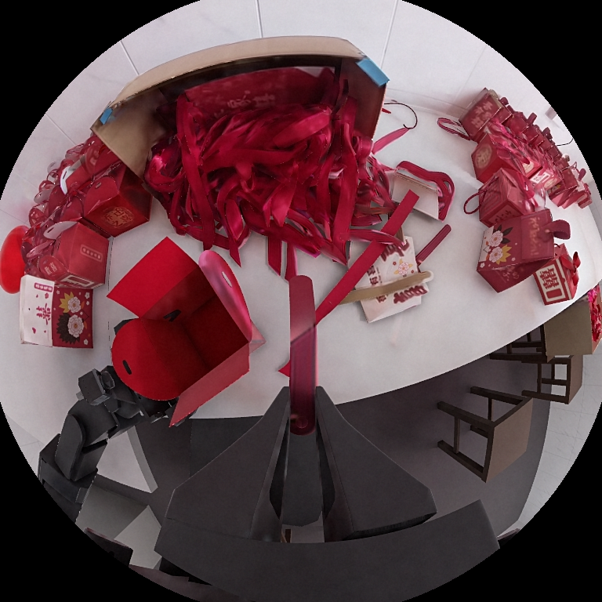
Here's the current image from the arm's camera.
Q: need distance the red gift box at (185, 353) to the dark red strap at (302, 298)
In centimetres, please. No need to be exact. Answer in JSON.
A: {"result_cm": 19}
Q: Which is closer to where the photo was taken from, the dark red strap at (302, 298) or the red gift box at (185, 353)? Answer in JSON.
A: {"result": "dark red strap"}
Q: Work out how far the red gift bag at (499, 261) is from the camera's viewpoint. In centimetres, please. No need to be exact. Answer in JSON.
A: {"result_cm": 24}
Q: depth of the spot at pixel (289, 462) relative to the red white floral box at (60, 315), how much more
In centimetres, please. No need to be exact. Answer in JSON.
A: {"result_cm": 48}
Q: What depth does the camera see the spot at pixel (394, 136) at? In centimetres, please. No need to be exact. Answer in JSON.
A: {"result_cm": 34}
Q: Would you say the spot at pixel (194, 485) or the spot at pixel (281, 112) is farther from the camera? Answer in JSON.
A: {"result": "spot at pixel (281, 112)"}
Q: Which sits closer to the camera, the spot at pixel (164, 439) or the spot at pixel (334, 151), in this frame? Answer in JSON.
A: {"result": "spot at pixel (334, 151)"}
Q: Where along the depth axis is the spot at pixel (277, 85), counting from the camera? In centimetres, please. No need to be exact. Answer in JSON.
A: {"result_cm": 19}
